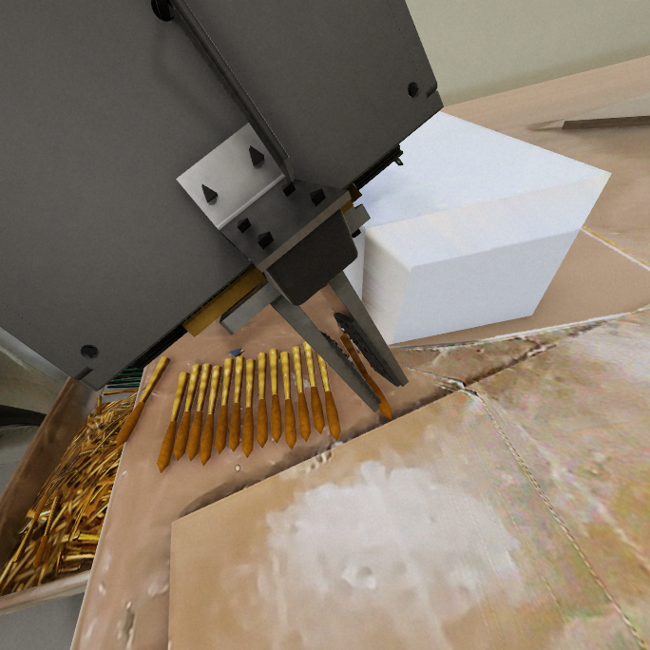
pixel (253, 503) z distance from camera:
0.120 m
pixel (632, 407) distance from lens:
0.127 m
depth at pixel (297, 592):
0.096 m
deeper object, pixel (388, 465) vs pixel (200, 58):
pixel (388, 465)
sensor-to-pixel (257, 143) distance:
0.083 m
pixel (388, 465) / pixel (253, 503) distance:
0.066 m
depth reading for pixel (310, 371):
0.169 m
